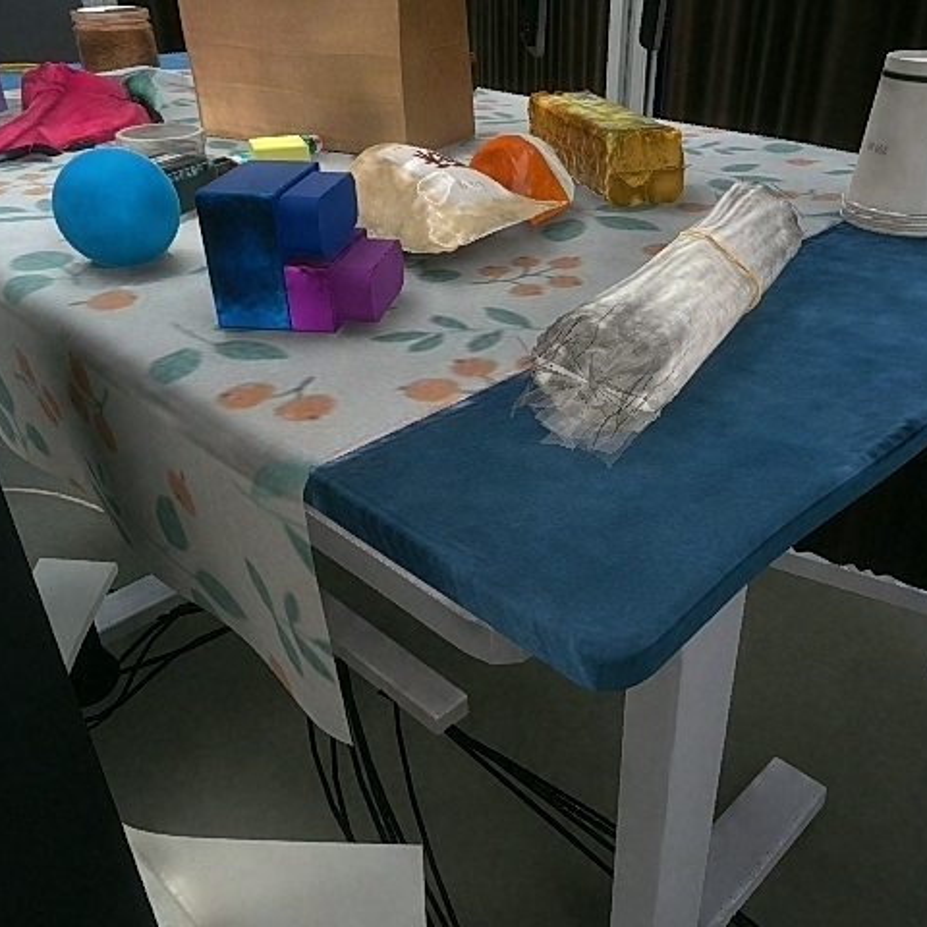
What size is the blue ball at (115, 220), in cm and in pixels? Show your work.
Real size ≈ 6.1 cm
Opposite edges: (115, 146), (115, 266)
Apparent size = 266 − 146 = 120 px
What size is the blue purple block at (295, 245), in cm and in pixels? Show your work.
Real size ≈ 9.2 cm
Opposite edges: (203, 243), (401, 249)
Apparent size = √((401 − 203)² + (249 − 243)²) = 198 px
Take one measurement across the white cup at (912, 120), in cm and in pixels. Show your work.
Real size ≈ 11.6 cm
Opposite edges: (901, 235), (919, 50)
Apparent size = √((919 − 901)² + (235 − 50)²) = 186 px
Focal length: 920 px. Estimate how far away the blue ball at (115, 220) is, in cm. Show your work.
Distance from the camera = focal length × real size ÷ apparent size = 920 × 6.1 ÷ 120 = 46.8 cm
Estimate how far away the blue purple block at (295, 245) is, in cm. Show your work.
Distance from the camera = focal length × real size ÷ apparent size = 920 × 9.2 ÷ 198 = 42.7 cm
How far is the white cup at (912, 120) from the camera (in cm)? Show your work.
Distance from the camera = focal length × real size ÷ apparent size = 920 × 11.6 ÷ 186 = 57.4 cm
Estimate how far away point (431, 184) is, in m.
0.509
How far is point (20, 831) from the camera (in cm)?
45.6
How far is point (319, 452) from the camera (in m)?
0.338
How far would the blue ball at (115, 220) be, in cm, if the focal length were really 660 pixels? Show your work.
Distance from the camera = focal length × real size ÷ apparent size = 660 × 6.1 ÷ 120 = 33.5 cm
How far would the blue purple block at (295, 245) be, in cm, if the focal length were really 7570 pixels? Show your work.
Distance from the camera = focal length × real size ÷ apparent size = 7570 × 9.2 ÷ 198 = 351.7 cm
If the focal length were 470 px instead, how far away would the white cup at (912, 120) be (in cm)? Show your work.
Distance from the camera = focal length × real size ÷ apparent size = 470 × 11.6 ÷ 186 = 29.3 cm
